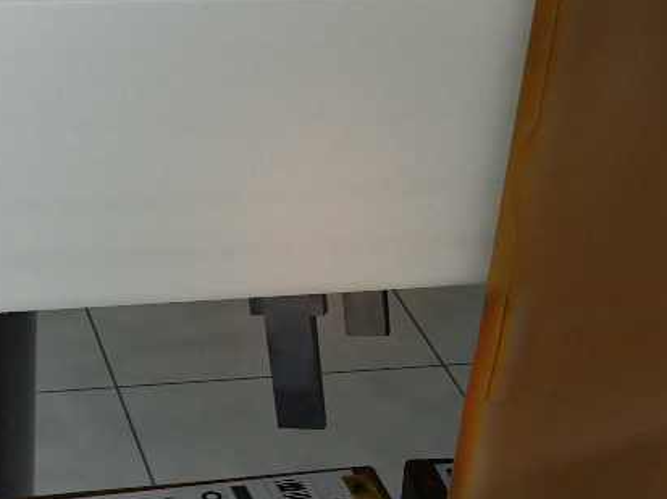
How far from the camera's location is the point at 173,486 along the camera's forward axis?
2.647ft

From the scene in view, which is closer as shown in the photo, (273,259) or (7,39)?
(7,39)

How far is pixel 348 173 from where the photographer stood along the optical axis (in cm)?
35.0

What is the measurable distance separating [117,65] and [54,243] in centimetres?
2.9

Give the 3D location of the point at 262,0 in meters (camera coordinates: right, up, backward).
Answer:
(-0.010, 0.037, -0.335)

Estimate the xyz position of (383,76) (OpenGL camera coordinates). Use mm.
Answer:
(8, 26, -345)

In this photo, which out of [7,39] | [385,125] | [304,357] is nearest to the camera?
[7,39]

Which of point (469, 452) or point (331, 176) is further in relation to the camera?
point (469, 452)

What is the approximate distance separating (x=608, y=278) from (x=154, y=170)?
0.246ft

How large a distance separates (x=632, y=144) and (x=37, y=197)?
92 mm

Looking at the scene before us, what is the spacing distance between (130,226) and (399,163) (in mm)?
43

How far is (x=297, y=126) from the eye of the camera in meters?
0.344

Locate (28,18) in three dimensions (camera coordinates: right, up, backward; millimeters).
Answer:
(-44, 33, -326)

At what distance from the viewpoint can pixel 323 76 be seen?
34.2cm

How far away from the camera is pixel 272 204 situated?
349 millimetres

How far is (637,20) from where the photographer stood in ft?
1.129

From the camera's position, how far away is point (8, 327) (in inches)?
49.56

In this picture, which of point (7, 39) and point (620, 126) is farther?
point (620, 126)

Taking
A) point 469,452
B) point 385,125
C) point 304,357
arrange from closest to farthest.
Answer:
point 385,125
point 469,452
point 304,357

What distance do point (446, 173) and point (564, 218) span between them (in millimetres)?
20

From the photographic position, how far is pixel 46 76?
0.331 meters

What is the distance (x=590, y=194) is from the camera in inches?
14.05

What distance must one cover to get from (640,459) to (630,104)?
0.067m
